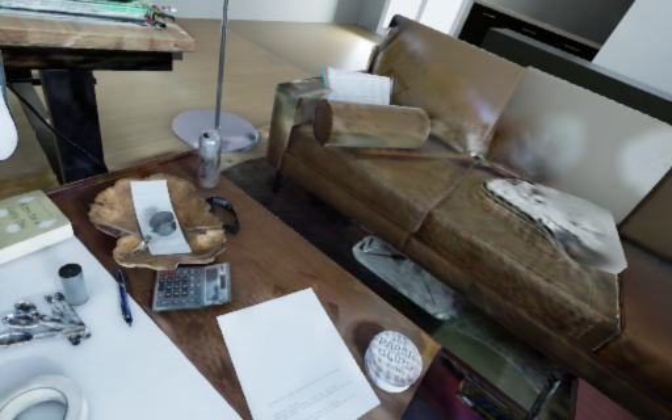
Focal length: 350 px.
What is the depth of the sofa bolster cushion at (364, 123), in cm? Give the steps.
Actual size ≈ 48.5 cm
Opposite edges: (312, 121), (430, 127)
Apparent size = √((430 − 312)² + (127 − 121)²) = 118 px
Depth = focal length × actual size / apparent size = 350 × 48.5 / 118 = 143.9 cm
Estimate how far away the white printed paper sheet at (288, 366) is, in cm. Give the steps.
Actual size ≈ 21.4 cm
Opposite edges: (241, 384), (346, 346)
Apparent size = √((346 − 241)² + (384 − 346)²) = 112 px
Depth = focal length × actual size / apparent size = 350 × 21.4 / 112 = 66.9 cm
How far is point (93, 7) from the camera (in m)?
0.83
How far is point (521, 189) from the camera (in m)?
1.34
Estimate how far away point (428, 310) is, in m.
1.38
